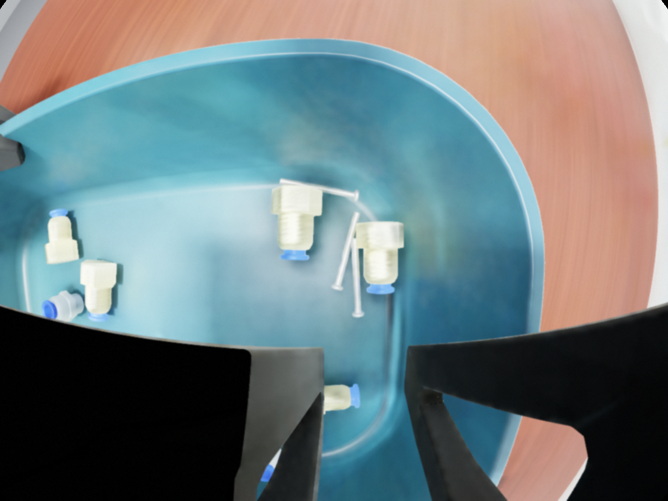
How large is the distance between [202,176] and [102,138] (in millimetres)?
46

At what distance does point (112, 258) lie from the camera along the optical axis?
10.4 cm

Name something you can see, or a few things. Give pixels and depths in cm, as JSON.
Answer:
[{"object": "cream connector", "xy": [297, 197], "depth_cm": 9.5}]

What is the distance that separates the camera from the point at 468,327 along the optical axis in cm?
7.4

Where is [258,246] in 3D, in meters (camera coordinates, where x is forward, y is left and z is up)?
(0.110, 0.030, 0.002)

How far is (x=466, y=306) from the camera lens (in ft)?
0.249

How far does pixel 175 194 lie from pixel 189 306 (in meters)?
0.048

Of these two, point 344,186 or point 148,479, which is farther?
point 344,186

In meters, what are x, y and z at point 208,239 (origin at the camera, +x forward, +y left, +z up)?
(0.108, 0.051, 0.005)

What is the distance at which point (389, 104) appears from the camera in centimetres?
6.1

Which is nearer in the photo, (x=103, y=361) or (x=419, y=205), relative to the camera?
(x=103, y=361)

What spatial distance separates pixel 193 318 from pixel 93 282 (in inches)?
1.87

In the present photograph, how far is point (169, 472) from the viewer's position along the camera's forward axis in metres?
0.014

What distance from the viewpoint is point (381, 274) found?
0.100 meters

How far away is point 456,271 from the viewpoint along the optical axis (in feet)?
0.263

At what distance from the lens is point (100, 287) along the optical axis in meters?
0.091

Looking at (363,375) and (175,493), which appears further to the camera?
(363,375)

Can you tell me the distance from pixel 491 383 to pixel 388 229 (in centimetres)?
7.2
